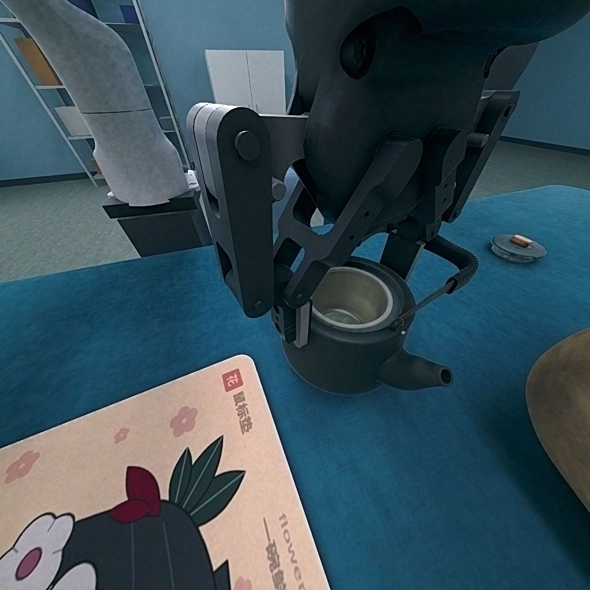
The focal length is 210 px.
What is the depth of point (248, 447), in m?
0.149
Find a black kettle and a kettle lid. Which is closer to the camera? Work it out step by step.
Black kettle: at (347, 366), depth ≈ 12.1 cm
Kettle lid: at (505, 248), depth ≈ 29.8 cm
Depths: 12.1 < 29.8
Answer: black kettle
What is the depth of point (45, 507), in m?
0.129
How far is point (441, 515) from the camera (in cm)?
12.6
